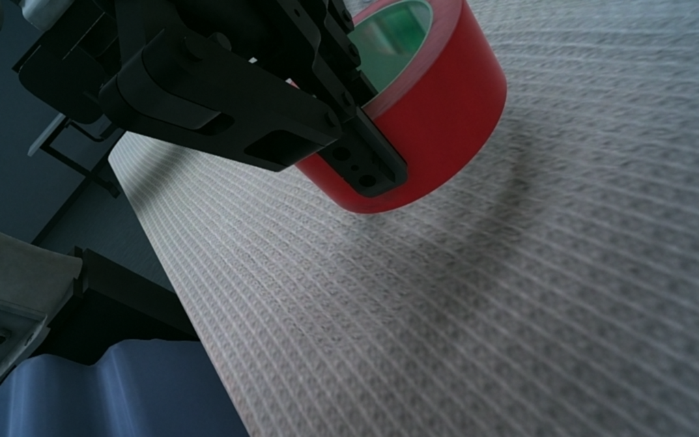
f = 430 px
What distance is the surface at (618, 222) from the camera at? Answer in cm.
~16.1 cm
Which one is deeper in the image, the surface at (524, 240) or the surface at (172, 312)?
the surface at (172, 312)
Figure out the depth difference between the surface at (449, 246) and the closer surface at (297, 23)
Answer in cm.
~8.6 cm
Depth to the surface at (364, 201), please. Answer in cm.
~19.2 cm
